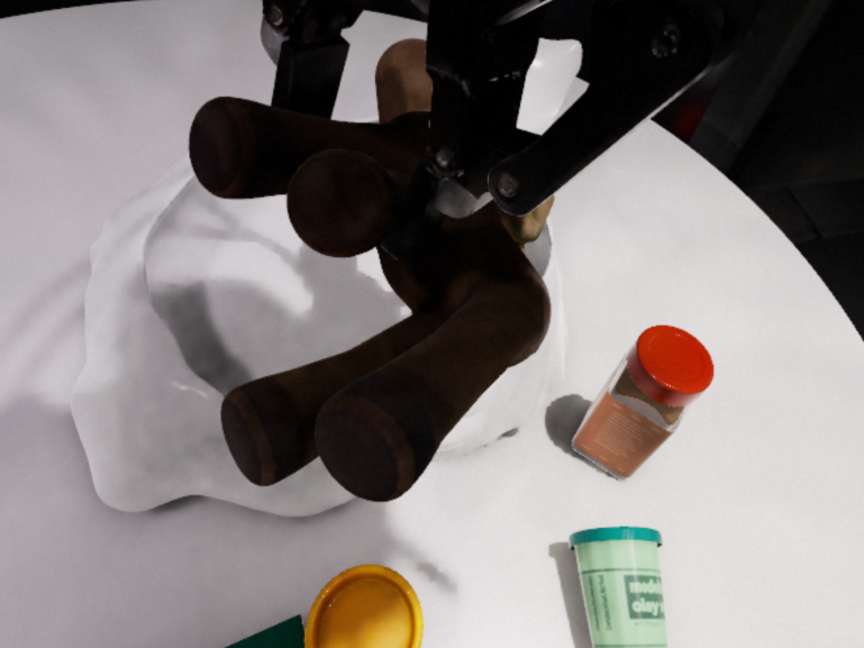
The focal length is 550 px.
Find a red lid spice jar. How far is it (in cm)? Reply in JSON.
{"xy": [642, 423], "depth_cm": 31.5}
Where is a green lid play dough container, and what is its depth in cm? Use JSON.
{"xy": [620, 622], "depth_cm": 27.3}
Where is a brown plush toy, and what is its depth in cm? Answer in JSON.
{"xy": [425, 357], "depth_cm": 14.7}
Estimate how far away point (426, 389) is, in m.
0.136
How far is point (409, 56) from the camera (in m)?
0.276
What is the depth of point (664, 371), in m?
0.293
